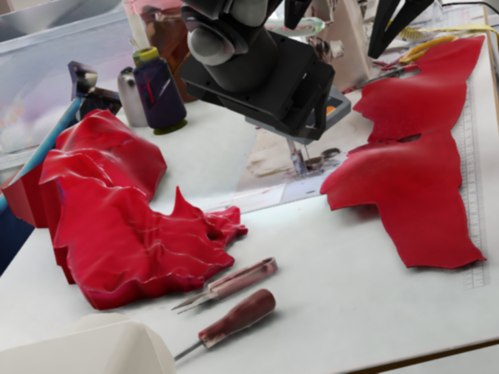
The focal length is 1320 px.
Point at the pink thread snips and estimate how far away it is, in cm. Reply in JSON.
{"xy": [230, 282], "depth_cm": 120.5}
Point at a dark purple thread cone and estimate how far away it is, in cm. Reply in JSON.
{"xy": [158, 94], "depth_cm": 173.8}
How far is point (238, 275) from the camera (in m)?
1.220
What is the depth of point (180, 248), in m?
1.275
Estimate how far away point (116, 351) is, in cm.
64.5
